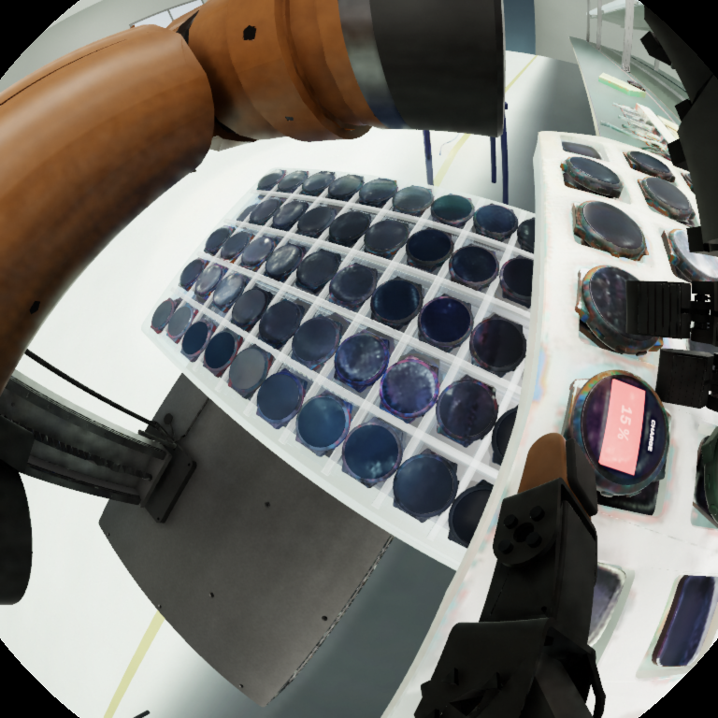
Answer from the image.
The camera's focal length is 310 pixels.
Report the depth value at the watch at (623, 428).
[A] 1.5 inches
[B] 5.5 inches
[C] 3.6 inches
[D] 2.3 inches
C

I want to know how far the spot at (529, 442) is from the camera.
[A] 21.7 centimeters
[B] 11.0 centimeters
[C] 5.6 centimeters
B

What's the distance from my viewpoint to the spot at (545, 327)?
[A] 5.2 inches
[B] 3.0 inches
A

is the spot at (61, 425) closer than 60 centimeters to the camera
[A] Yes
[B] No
A

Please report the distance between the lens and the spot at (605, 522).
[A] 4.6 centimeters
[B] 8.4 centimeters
B

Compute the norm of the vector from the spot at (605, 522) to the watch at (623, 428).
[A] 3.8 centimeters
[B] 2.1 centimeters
A

